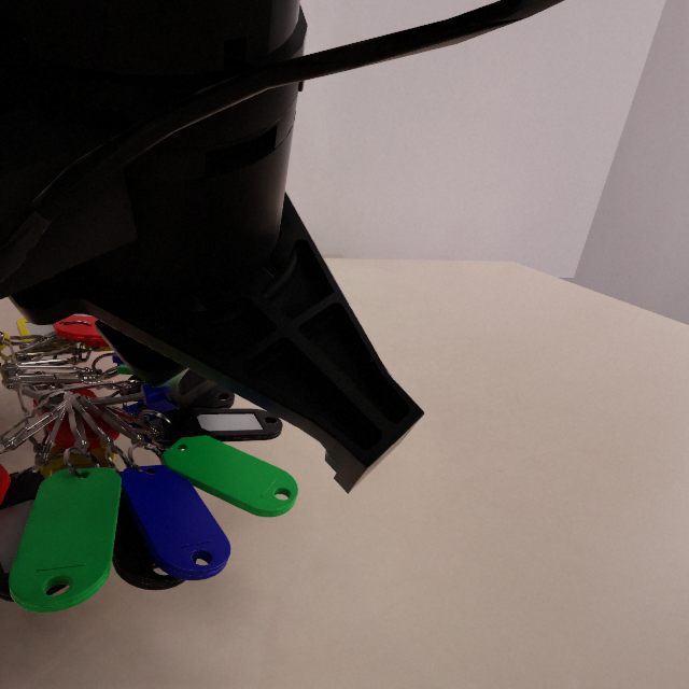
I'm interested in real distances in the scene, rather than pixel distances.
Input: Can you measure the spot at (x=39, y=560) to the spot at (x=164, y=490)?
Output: About 1.5 inches.
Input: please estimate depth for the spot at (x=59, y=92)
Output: About 2.9 inches.
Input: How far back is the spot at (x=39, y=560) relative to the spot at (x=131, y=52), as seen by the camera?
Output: About 2.1 inches.
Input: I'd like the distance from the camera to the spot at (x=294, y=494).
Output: About 6.6 inches.
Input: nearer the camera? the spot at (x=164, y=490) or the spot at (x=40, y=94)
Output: The spot at (x=40, y=94).
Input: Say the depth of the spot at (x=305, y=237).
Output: About 5.3 inches.
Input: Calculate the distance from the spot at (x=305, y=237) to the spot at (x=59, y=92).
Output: About 2.7 inches.
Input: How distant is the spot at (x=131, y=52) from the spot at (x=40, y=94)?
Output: About 0.8 inches.
